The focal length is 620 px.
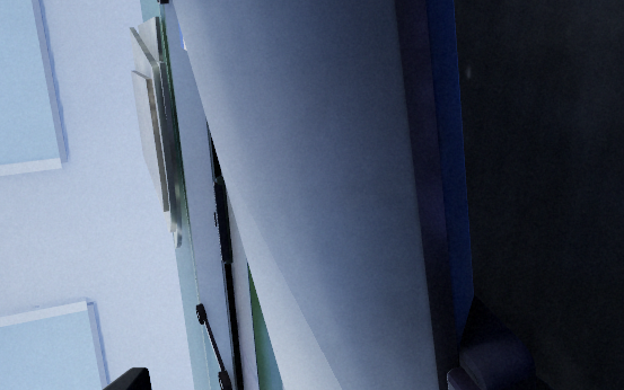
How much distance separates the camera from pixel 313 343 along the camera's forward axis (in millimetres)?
158

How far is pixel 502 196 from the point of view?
0.13 m

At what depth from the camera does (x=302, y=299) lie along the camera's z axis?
15.0 cm

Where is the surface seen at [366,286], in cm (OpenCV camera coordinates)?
(0.7, 1.3, 8.5)

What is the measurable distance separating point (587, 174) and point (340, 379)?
6.6 cm

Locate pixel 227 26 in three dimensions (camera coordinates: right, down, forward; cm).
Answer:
(-1.7, -3.5, 12.7)

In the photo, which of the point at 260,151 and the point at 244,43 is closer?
the point at 244,43

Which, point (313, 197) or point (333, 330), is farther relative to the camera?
point (333, 330)

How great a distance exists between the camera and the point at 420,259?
0.06 meters

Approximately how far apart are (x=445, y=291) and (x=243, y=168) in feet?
0.42

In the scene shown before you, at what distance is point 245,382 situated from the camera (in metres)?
0.52

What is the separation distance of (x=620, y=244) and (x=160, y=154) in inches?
26.47

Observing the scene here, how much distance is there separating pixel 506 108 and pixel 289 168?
46 millimetres

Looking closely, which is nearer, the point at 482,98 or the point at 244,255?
the point at 482,98

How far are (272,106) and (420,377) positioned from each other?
0.179 ft

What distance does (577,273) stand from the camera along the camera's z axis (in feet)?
0.36

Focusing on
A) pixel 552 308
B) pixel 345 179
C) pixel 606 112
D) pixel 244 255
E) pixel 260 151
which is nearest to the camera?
pixel 345 179

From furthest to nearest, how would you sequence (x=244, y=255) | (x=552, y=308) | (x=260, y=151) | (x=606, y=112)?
(x=244, y=255) > (x=260, y=151) > (x=552, y=308) > (x=606, y=112)

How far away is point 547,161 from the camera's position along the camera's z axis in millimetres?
114

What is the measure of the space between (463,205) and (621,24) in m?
0.05

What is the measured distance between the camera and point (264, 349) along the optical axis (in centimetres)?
43.8

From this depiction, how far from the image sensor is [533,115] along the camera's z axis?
0.379ft

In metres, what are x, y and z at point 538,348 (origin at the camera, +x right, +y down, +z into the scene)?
(0.046, 0.031, 0.125)
